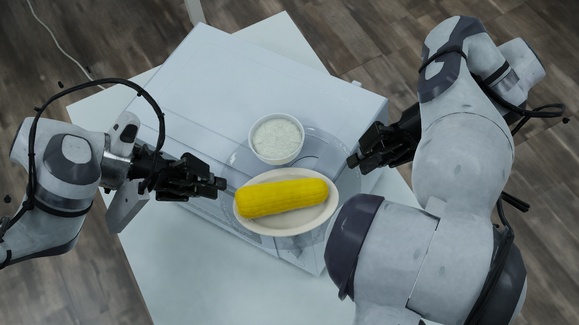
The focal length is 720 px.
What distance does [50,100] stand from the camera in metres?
1.06

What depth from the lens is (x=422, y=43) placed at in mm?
2727

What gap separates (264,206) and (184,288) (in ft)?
1.24

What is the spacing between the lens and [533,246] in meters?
2.25

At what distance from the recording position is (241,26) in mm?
2865

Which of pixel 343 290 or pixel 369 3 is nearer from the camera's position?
pixel 343 290

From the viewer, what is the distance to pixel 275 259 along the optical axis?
148.7cm

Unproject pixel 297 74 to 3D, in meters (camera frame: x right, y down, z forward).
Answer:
(0.016, -0.173, 1.407)

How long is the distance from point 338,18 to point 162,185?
176.4 centimetres

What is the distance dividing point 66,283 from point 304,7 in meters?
1.40

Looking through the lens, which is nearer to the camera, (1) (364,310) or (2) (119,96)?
(1) (364,310)

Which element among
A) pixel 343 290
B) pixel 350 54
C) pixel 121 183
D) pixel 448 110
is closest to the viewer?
pixel 343 290

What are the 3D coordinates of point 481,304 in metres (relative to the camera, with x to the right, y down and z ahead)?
(0.190, 0.141, 0.713)

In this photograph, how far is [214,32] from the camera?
1487 mm

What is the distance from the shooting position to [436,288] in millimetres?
724

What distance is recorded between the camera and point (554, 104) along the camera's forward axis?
3.736 ft

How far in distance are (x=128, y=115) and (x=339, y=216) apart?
524 mm

